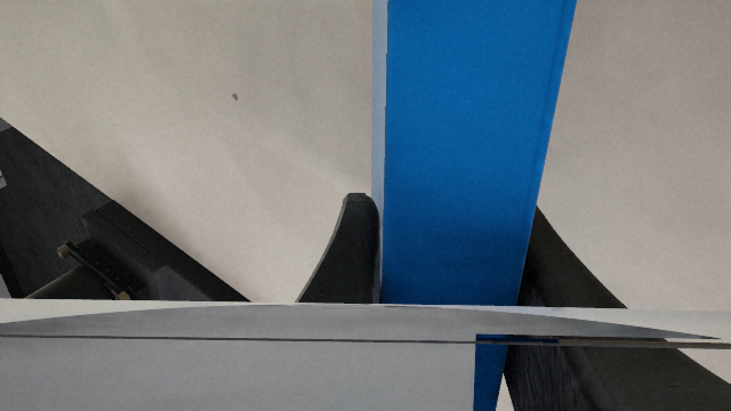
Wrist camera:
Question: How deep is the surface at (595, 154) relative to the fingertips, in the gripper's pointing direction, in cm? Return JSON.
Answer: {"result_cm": 7.6}

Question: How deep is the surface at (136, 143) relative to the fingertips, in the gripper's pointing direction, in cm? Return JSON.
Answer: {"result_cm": 26.4}

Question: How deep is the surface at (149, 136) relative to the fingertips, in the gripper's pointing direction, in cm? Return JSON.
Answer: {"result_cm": 25.3}

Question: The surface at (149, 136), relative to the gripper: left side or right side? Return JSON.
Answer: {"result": "left"}

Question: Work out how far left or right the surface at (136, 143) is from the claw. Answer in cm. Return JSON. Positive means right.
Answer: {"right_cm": -15.3}

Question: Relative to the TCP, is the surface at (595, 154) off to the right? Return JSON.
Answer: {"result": true}

